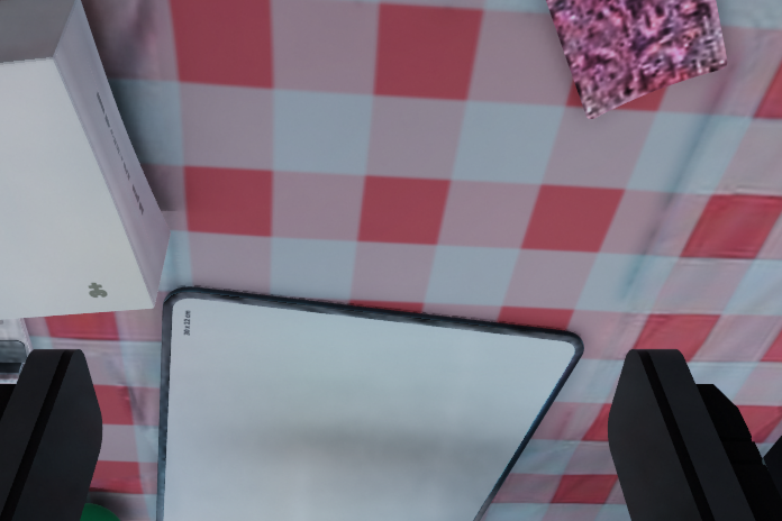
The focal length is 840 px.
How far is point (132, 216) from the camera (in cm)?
33.1
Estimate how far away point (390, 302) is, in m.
0.44
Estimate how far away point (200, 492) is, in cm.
57.2
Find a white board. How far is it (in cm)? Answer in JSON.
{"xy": [266, 451], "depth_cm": 53.6}
